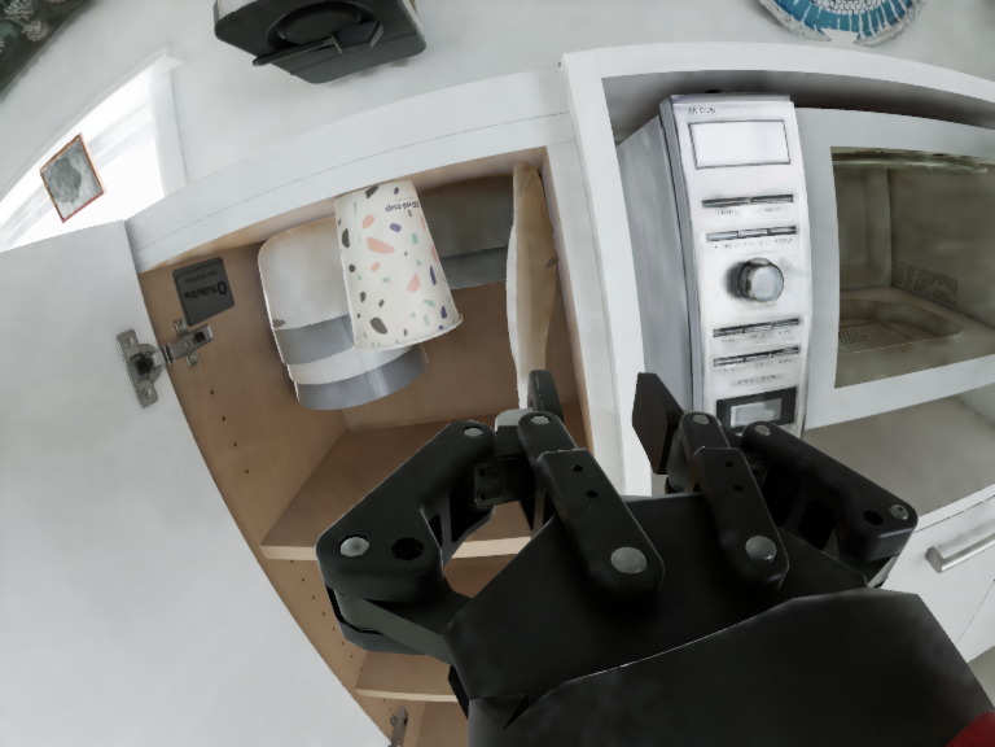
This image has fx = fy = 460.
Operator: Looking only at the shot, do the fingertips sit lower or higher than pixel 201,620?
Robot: In the shot, the fingertips appear higher than pixel 201,620.
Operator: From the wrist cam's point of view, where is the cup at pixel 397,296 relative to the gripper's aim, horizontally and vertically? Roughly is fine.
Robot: 10 centimetres to the left and 0 centimetres up in the gripper frame.
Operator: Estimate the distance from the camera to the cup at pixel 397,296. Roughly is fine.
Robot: The cup at pixel 397,296 sits about 30 centimetres away.
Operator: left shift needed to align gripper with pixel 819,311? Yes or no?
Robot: No.
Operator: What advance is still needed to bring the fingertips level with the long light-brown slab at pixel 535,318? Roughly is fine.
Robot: Around 28 centimetres to go.
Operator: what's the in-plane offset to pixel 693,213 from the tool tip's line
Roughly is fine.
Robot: Shift 9 centimetres to the right and 6 centimetres up.
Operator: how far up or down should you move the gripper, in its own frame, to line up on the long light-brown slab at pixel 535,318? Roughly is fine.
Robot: The gripper's vertical error to the long light-brown slab at pixel 535,318, expressed in its own frame, is 5 centimetres down.
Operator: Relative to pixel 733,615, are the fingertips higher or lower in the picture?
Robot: The fingertips are higher in the picture.
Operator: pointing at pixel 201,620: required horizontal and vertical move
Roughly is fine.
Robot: About 31 centimetres to the left and 26 centimetres down.
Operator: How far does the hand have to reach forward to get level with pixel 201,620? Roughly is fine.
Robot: That'd be 6 centimetres.
